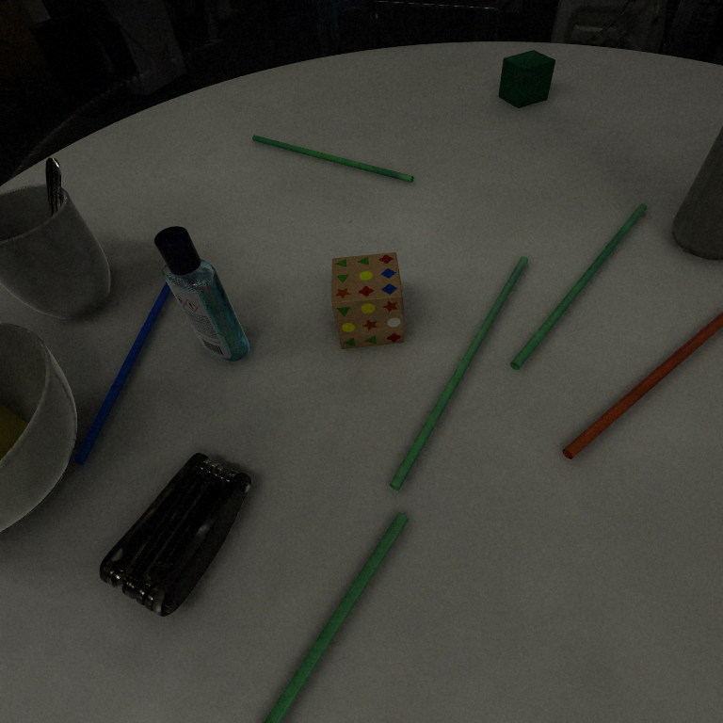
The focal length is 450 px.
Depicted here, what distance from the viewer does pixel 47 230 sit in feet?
1.182

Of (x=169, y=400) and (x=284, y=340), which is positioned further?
(x=284, y=340)

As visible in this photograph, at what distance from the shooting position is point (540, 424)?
314 mm

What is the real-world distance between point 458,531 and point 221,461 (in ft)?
0.557

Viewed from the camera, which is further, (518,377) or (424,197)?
(424,197)

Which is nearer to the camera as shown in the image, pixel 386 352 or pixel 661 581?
pixel 661 581

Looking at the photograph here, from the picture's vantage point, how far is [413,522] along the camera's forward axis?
280 mm

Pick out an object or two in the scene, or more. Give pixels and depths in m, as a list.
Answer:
- blue stick (106, 405): 0.352 m
- green stick (520, 358): 0.342 m
- puzzle cube (378, 323): 0.352 m
- small teal bottle (203, 303): 0.323 m

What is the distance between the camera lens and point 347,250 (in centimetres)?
45.7

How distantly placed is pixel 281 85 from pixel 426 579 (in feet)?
2.606

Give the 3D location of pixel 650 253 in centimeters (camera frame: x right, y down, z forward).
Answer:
(26.7, -10.0, 41.2)

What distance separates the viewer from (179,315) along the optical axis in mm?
420

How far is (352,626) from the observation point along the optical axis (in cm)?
24.8

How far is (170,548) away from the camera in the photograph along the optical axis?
26.8 cm

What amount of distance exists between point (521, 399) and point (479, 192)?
0.278m

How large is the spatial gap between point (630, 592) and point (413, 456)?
141mm

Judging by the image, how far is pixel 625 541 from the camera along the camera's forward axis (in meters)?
0.261

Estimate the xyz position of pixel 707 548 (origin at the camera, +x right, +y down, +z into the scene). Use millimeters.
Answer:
(198, 107, 255)
